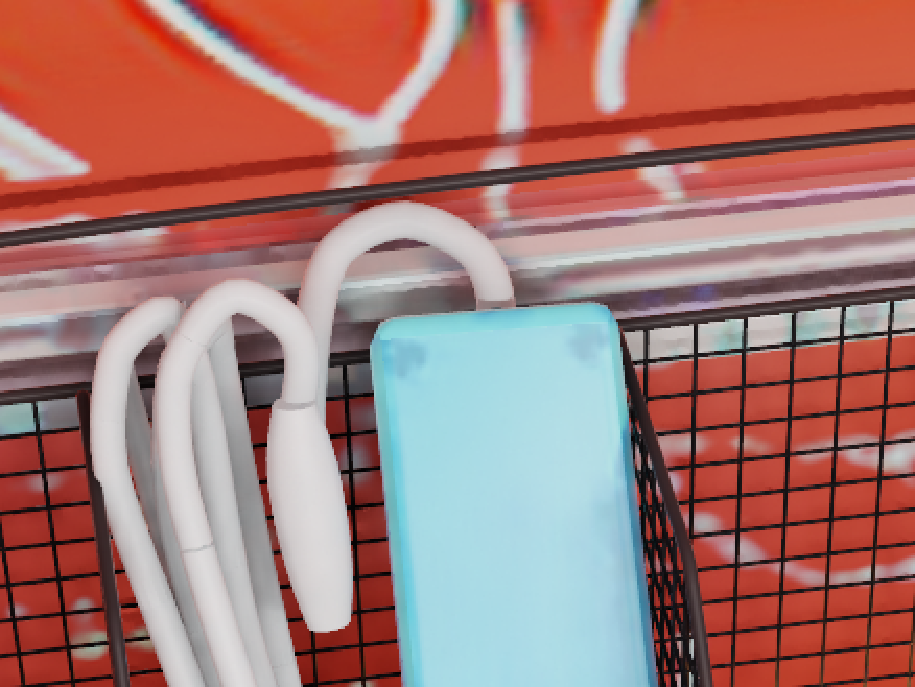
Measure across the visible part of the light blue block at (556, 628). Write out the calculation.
Actual size ≈ 5.1 cm
Opposite edges: (399, 658), (649, 611)
Size in the image = √((649 - 399)² + (658 - 611)²) = 254 px
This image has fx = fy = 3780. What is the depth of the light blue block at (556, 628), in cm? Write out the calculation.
Depth = focal length × actual size / size in the image = 3780 × 5.1 / 254 = 75.9 cm
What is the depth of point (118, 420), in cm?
73.2
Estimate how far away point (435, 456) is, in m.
0.747
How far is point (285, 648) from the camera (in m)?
0.768
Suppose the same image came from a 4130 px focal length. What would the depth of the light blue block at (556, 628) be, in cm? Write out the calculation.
Depth = focal length × actual size / size in the image = 4130 × 5.1 / 254 = 82.9 cm
